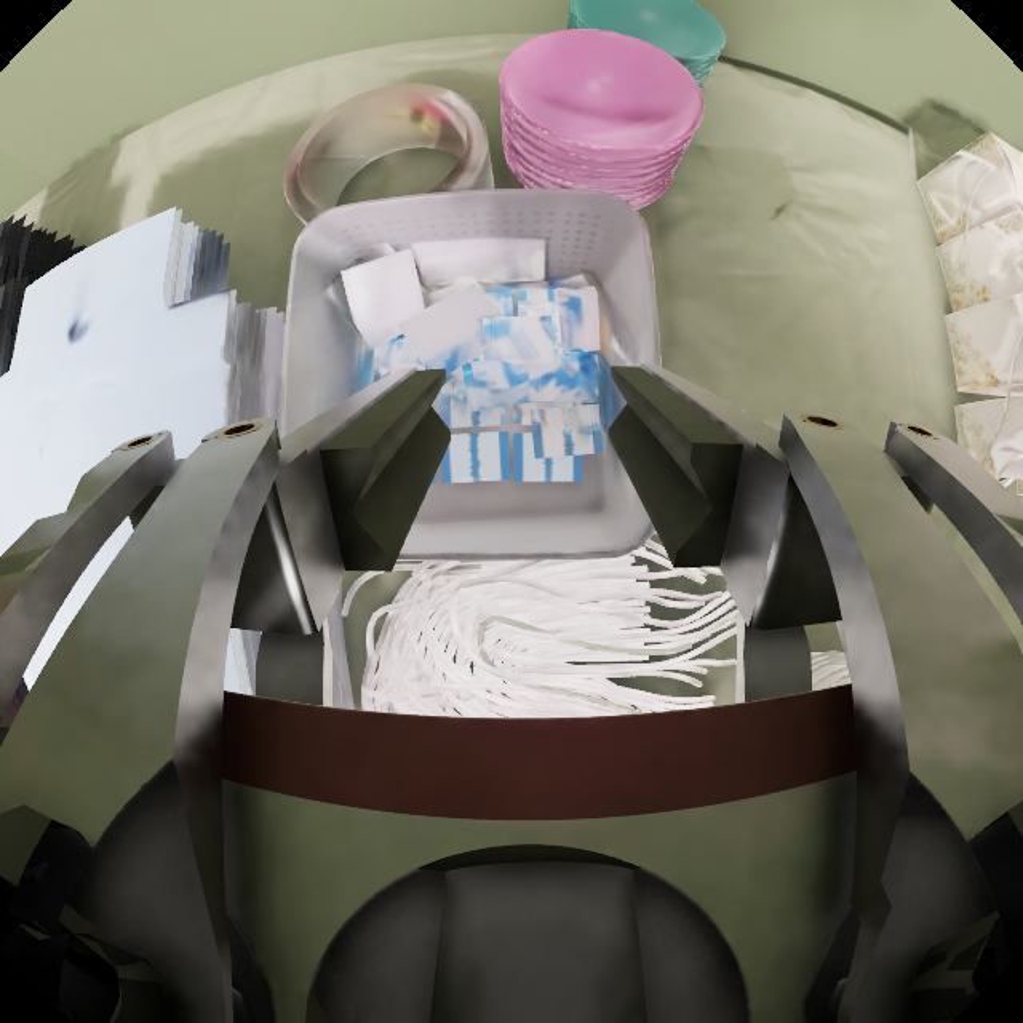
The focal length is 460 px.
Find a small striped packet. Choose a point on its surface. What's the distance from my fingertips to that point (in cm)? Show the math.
Where the fingertips would meet: pixel (529, 401), depth ≈ 11.7 cm
Small striped packet: pixel (550, 429), depth ≈ 20.3 cm
Ahead = object depth − fingertip depth = 20.3 − 11.7 = 8.6 cm
Right of the fingertips ≈ 1.3 cm
Down from the fingertips ≈ -0.8 cm
Total distance = √(ahead² + right² + down²) = √(8.6² + 1.3² + (-0.8)²) = 8.7 cm
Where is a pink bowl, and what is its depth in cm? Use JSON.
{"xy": [566, 74], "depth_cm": 14.3}
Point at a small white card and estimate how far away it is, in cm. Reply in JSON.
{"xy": [371, 290], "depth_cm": 17.9}
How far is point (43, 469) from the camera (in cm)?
12.9
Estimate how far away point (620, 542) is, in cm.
15.8
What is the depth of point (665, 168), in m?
0.14
